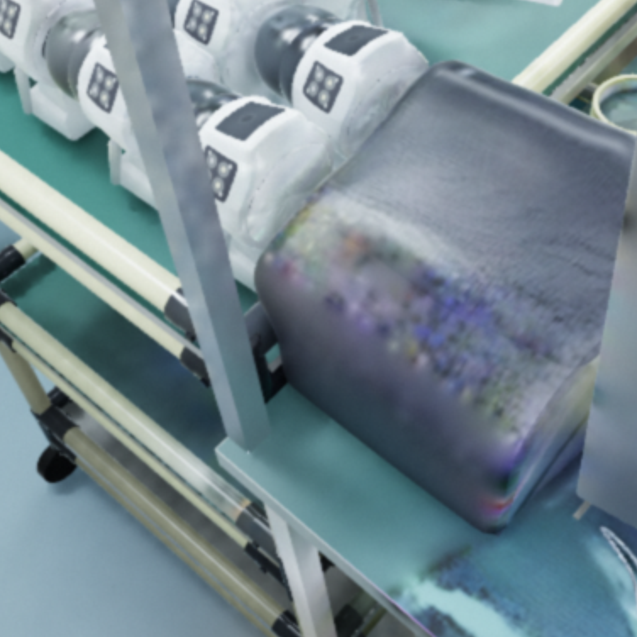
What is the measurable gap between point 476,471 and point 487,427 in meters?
0.04

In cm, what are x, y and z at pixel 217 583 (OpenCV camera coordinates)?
(-13.4, 35.5, 140.2)

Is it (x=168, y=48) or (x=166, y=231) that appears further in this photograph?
(x=166, y=231)

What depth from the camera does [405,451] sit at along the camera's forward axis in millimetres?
699

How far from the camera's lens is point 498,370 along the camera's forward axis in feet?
2.01

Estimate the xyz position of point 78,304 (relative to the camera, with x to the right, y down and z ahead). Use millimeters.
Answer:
(-306, -20, 1302)

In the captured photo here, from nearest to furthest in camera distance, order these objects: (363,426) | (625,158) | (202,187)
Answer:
(202,187) → (625,158) → (363,426)

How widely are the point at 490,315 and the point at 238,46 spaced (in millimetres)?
351

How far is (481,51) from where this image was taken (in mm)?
973

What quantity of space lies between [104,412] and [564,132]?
71.6 centimetres

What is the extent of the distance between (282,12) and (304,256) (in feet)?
0.80

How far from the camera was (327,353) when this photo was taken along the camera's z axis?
682 mm

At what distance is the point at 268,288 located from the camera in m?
0.70

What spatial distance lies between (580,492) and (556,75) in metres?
0.44

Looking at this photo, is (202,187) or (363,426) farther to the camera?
(363,426)

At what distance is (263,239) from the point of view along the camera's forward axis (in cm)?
74.6

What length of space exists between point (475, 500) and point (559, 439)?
0.231ft

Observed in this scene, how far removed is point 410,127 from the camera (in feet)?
2.34

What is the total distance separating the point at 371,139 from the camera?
0.72 m

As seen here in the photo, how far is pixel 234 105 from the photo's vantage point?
0.73 m

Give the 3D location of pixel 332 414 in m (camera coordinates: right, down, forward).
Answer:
(0.011, 0.071, 0.760)

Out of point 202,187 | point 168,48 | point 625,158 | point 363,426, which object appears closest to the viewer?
point 168,48

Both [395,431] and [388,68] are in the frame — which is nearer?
[395,431]
